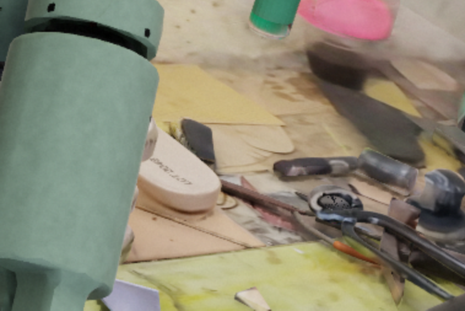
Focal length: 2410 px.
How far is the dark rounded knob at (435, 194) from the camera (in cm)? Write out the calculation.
Physical span ≈ 5.8 cm
Endpoints: (434, 169), (439, 238)
Span in pixels = √((439 - 434)² + (238 - 169)²) = 69 px
Distance = focal length × physical span / span in pixels = 2410 × 5.8 / 69 = 202.6 cm
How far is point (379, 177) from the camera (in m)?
2.062
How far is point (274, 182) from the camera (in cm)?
200.8
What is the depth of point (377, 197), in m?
2.047
